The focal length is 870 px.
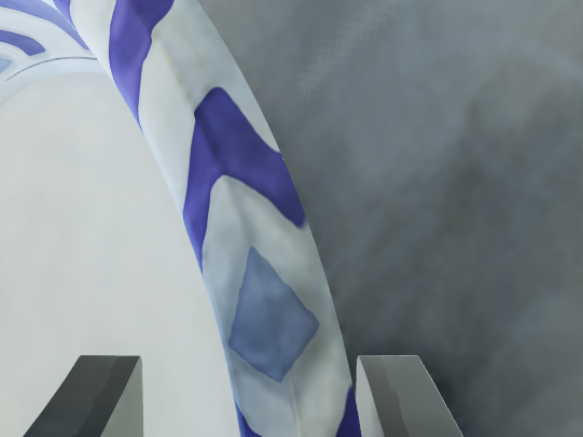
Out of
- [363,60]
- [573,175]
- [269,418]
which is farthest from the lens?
[363,60]

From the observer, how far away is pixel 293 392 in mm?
74

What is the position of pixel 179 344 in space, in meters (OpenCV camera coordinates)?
(-0.018, 0.020, 0.136)

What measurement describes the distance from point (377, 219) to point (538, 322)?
0.093 ft

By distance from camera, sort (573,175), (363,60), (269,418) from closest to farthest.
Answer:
(269,418), (573,175), (363,60)

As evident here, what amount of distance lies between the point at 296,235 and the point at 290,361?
0.035 ft

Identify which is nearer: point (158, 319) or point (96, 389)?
point (96, 389)

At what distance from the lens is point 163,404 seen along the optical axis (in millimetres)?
140

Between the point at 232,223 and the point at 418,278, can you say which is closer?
the point at 232,223

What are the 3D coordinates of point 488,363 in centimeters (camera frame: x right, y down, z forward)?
(2.3, 1.7, 10.4)

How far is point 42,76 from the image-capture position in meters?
0.15

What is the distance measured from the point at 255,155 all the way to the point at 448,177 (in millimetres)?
42

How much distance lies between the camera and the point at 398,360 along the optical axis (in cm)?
10.4

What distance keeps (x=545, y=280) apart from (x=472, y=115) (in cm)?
2.3

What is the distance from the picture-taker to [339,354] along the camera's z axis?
0.07 m

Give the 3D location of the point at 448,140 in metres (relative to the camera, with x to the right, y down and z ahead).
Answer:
(0.020, -0.010, 0.112)

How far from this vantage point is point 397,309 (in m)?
0.12

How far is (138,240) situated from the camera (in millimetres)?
139

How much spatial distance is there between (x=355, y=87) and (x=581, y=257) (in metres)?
0.04

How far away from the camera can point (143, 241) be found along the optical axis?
5.44 inches

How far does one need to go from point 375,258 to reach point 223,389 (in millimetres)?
32

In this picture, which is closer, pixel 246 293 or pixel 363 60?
pixel 246 293

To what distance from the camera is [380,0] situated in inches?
4.84
